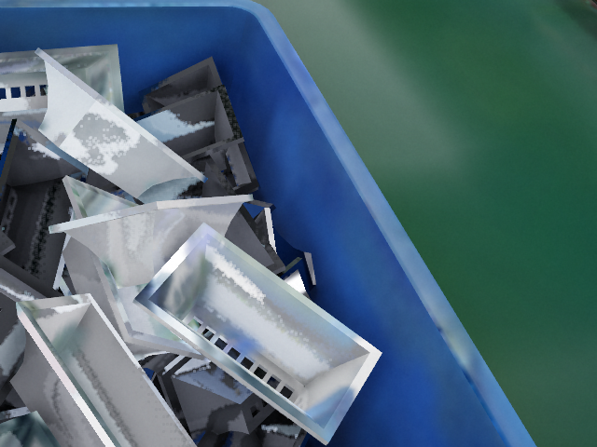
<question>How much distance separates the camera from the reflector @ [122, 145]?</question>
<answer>~29.1 centimetres</answer>
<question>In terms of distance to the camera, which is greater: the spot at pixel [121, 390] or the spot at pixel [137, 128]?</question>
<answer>The spot at pixel [137, 128]</answer>
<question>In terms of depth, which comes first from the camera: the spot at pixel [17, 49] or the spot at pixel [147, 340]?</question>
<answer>The spot at pixel [147, 340]</answer>
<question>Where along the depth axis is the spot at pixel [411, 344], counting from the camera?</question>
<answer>~26.2 centimetres</answer>
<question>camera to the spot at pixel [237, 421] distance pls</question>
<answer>~26.6 centimetres</answer>
